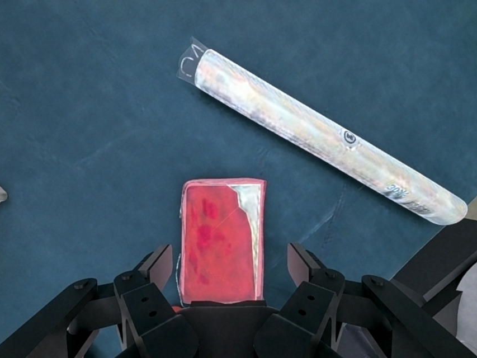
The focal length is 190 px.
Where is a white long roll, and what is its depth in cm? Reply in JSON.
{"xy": [270, 98], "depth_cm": 16.9}
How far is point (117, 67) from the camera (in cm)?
19.3
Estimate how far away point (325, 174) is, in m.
0.21
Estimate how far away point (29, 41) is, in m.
0.19
